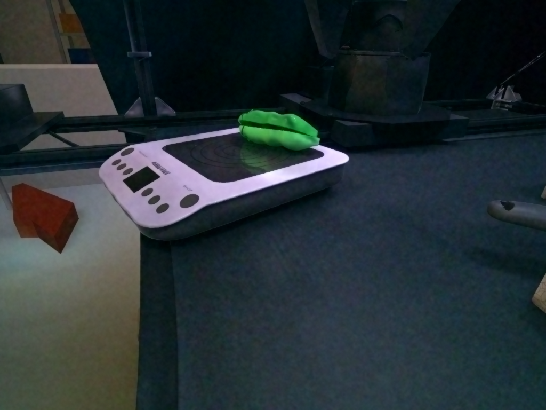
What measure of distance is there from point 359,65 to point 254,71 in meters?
0.208

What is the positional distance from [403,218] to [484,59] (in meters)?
0.619

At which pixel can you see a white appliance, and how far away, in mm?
(166,203), 196 mm

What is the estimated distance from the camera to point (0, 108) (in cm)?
35.6

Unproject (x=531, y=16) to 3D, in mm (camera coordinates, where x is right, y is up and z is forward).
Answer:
(512, 372, 606)

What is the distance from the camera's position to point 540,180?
31.4 cm

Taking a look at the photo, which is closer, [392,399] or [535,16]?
[392,399]

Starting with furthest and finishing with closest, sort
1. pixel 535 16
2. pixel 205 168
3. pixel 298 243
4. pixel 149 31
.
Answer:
pixel 535 16 > pixel 149 31 > pixel 205 168 > pixel 298 243

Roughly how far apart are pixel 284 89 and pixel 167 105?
0.220 meters

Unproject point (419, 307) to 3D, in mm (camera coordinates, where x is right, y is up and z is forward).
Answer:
(76, -53, 158)

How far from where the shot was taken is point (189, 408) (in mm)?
112

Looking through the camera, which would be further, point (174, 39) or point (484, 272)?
point (174, 39)

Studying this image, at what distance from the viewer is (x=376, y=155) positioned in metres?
0.379

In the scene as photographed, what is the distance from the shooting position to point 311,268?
18.5 centimetres

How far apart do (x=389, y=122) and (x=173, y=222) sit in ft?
0.952

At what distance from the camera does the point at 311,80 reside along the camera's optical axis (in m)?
0.555

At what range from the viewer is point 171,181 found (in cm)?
21.7

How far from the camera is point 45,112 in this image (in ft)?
1.474
